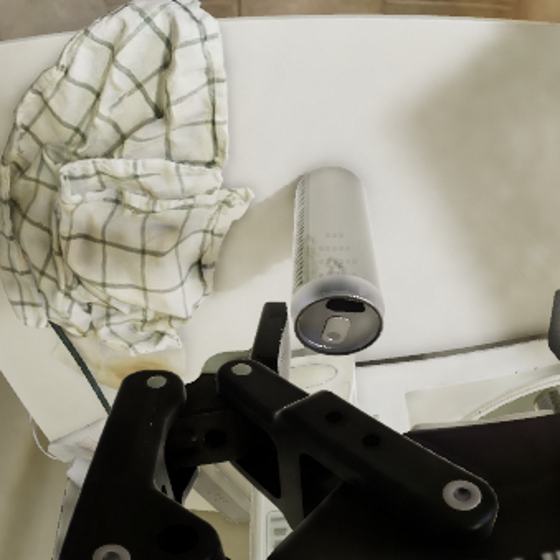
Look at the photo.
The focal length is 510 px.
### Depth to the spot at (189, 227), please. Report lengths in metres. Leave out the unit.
0.432

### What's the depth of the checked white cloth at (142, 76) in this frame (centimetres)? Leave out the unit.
35.2

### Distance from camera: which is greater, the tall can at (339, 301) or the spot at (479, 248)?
spot at (479, 248)

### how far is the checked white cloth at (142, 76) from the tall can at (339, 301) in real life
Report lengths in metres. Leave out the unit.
0.222

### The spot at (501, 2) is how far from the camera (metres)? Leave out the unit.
0.922

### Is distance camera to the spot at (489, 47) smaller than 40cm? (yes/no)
yes

